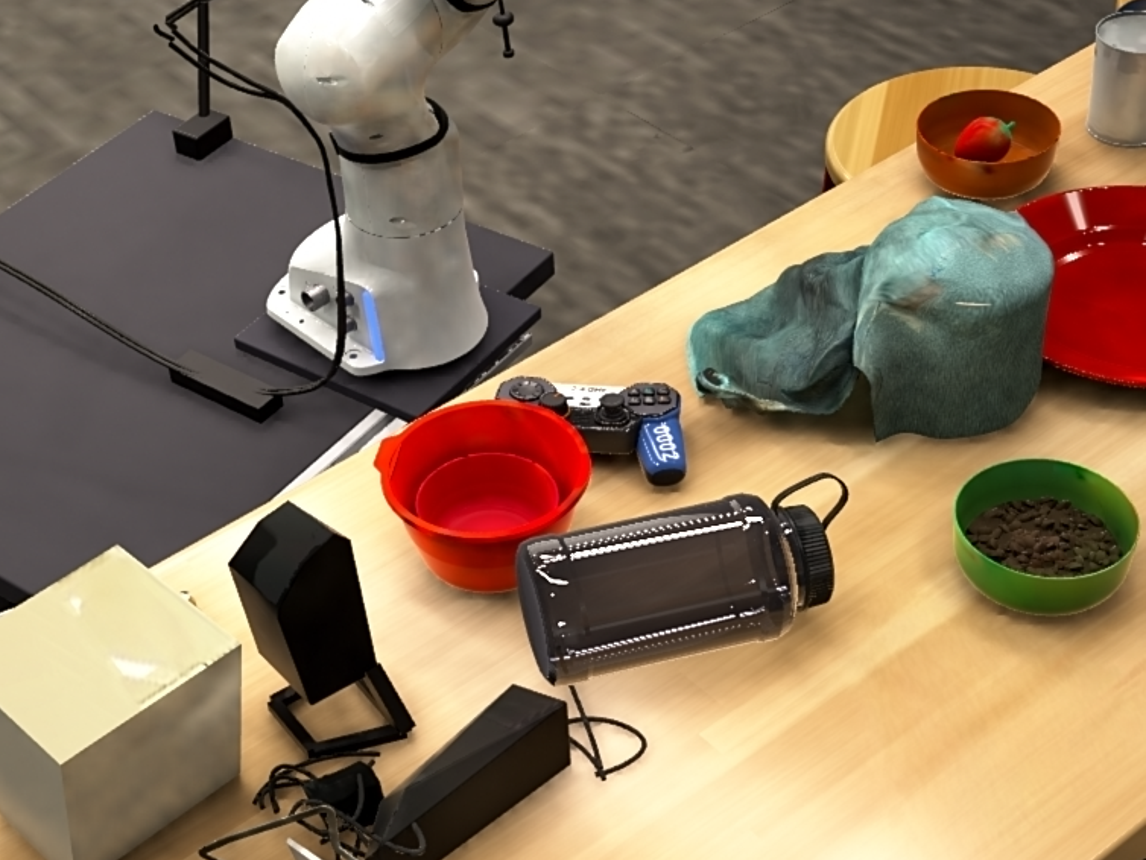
The real-world width of the dark container at 566,584 is close to 0.10 m.
Along the camera's viewing axis, the white box at 79,758 is 1.13 m out.
In this image, the depth of the dark container at 566,584 is roughly 1.27 m.
The real-world length of the dark container at 566,584 comes to approximately 0.19 m.
